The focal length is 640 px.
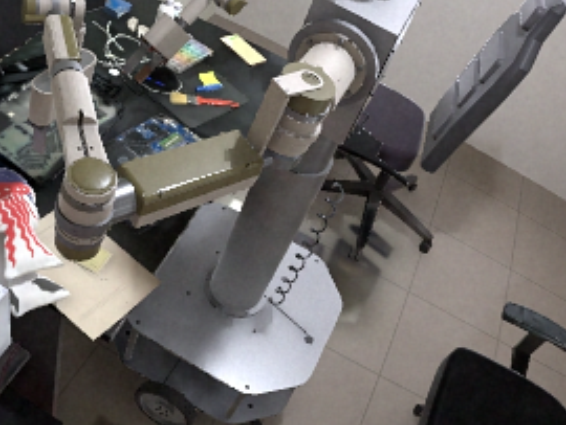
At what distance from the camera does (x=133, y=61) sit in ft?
5.026

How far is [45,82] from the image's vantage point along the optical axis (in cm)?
102.8

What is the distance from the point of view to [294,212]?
60.02 inches

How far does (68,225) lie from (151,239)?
64.9 cm

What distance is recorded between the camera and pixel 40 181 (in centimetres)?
138.1

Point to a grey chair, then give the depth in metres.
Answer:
(516,55), 2.053 metres

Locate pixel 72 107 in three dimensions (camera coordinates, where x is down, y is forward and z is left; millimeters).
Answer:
(-135, 793, 272)

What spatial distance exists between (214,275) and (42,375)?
55.8cm

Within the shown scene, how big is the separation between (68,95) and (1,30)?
2.524 ft

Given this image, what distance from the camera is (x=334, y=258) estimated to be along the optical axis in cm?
261.0

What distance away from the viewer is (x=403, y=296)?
8.514ft

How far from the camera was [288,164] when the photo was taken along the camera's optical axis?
0.992 meters

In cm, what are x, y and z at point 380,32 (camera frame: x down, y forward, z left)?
(-31.2, 108.5, -17.3)

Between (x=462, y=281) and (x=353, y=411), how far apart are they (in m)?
0.893

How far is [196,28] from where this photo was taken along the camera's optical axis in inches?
80.19
